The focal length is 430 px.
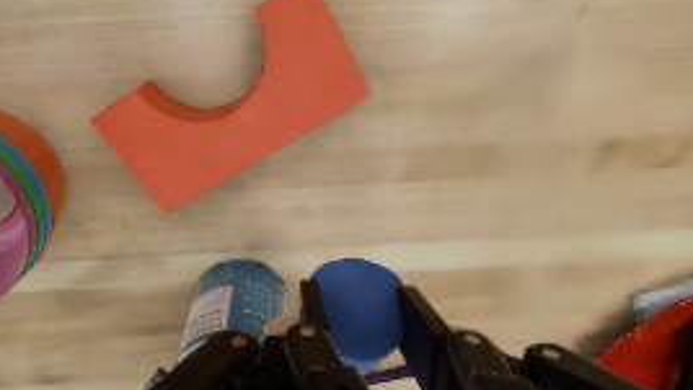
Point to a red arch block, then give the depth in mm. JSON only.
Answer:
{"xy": [316, 55], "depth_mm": 236}

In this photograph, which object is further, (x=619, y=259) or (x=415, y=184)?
(x=619, y=259)

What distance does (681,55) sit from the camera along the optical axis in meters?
0.314

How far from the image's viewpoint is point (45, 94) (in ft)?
0.819

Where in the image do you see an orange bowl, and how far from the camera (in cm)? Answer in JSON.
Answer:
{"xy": [6, 130], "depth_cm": 22.0}

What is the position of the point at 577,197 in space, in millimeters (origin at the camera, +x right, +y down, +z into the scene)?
(164, 1, 350)

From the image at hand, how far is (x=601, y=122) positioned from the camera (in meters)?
0.326

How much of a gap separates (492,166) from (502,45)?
0.275 feet

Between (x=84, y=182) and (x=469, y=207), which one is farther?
(x=469, y=207)

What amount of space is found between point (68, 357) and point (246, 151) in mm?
266

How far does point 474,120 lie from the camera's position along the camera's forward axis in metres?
0.309

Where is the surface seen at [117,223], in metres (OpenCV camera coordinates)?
(-0.176, 0.021, 0.296)

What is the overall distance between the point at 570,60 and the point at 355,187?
0.526 feet

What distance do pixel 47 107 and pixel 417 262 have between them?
0.959ft

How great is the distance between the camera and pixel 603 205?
35.6 cm

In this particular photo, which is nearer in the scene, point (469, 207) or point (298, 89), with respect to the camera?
point (298, 89)

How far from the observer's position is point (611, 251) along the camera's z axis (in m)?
0.377

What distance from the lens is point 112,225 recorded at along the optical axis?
0.973 feet

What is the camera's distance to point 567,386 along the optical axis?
4.48 inches
